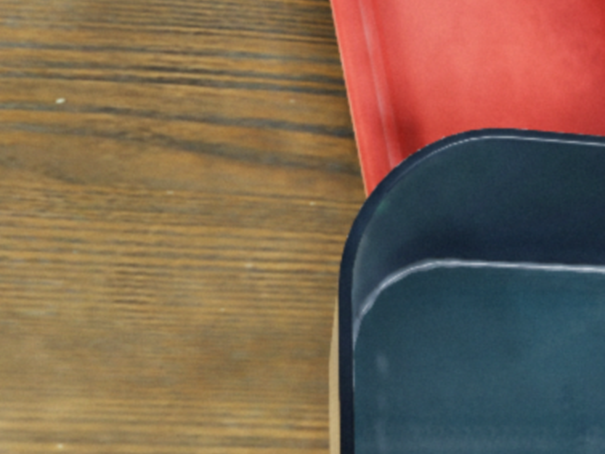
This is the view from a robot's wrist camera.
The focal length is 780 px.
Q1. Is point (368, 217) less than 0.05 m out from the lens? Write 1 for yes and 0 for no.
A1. 0

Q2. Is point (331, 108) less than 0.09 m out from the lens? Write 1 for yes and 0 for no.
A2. 0

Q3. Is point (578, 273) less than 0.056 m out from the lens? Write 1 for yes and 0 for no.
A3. 0

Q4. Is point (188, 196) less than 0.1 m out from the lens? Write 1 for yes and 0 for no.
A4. 0

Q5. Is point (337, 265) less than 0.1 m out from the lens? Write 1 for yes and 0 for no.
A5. 0

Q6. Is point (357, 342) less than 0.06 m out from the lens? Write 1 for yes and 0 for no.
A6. 0

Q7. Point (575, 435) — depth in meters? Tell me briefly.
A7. 0.121 m.

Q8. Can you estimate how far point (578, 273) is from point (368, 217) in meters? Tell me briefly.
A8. About 0.054 m apart.

